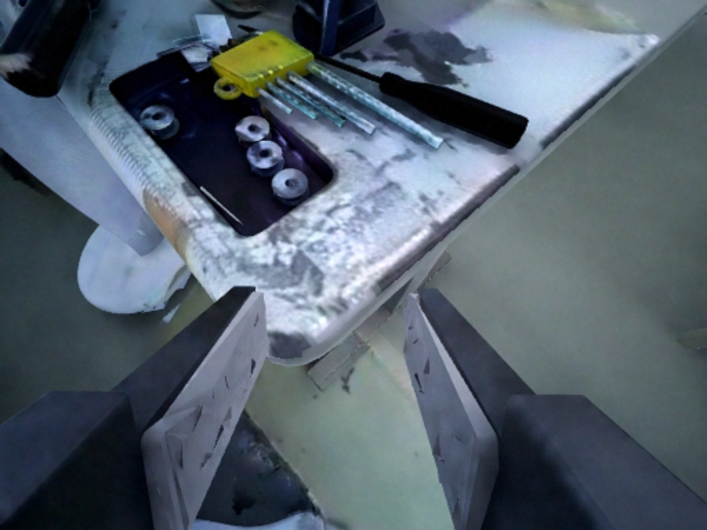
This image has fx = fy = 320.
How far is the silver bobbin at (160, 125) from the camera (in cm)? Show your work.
Physical span ~ 2.2 cm
Edge pixels: (150, 106), (167, 137)
Span in pixels = sqrt((167 - 150)**2 + (137 - 106)**2) = 35 px
Distance from the camera = focal length * physical span / span in pixels = 320 * 2.2 / 35 = 20.1 cm
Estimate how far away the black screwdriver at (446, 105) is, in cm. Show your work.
Physical span ~ 14.5 cm
Edge pixels: (313, 54), (523, 135)
Span in pixels = sqrt((523 - 313)**2 + (135 - 54)**2) = 225 px
Distance from the camera = focal length * physical span / span in pixels = 320 * 14.5 / 225 = 20.6 cm
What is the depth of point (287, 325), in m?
0.16
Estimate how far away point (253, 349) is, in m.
0.06
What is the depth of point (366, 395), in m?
0.89
